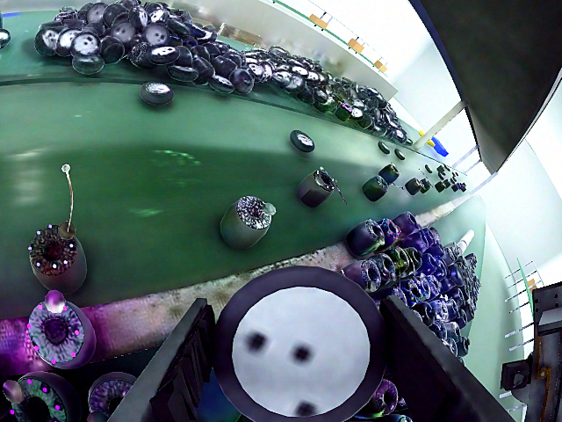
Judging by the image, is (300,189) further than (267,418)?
Yes

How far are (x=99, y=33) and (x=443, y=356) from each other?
0.604 metres

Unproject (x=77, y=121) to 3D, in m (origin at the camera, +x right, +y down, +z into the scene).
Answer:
(-0.278, -0.122, 0.244)

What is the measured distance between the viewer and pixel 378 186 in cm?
53.3

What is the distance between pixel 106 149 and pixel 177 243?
0.520ft

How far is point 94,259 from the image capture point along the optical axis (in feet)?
0.612

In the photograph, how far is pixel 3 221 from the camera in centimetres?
13.5

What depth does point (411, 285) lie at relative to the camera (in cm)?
36.2

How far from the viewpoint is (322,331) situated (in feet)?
0.231

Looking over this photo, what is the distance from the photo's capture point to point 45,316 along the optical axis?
99mm

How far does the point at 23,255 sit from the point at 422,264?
0.632 meters

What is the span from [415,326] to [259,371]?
0.163 feet

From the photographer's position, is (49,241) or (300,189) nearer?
(49,241)

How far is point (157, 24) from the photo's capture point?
1.135 ft

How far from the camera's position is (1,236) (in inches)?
5.04

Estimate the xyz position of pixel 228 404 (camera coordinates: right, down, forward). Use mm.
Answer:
(-43, 160, 159)

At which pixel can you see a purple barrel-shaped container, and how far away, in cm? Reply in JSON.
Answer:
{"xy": [58, 329], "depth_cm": 10.6}

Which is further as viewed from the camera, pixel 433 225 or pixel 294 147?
pixel 433 225
